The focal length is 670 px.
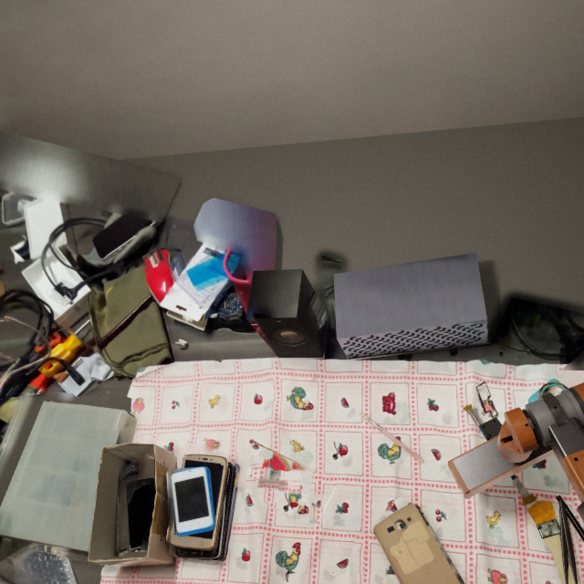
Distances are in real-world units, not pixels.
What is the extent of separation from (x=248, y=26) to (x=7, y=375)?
2.779ft

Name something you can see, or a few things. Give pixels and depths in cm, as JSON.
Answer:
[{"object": "olive green pouch", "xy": [119, 312], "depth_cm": 132.6}, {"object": "open cardboard box", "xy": [107, 545], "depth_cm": 108.5}, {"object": "wooden flat brush", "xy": [553, 539], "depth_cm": 94.2}, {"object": "grey box", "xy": [411, 318], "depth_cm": 106.1}]

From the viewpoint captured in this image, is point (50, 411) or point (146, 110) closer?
point (50, 411)

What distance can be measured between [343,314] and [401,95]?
2.006ft

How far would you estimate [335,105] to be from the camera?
59.78 inches

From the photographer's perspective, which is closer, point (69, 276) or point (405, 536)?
point (405, 536)

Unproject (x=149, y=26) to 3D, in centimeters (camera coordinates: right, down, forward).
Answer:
(-29.3, -54.3, 137.6)

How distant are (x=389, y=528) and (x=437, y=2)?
0.928 meters

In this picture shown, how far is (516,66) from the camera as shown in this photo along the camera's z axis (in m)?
1.352

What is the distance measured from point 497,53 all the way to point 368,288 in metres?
0.588

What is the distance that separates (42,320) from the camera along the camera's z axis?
1382 mm

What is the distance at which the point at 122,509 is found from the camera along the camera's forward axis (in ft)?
3.748

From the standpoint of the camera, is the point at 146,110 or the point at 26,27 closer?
the point at 26,27

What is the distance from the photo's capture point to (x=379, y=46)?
4.431 ft

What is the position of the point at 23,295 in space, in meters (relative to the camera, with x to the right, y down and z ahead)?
(-0.570, 0.007, 1.425)

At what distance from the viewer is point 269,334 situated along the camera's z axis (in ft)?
3.628

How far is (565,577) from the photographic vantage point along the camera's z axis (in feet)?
3.007

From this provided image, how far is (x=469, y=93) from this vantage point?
4.709 ft
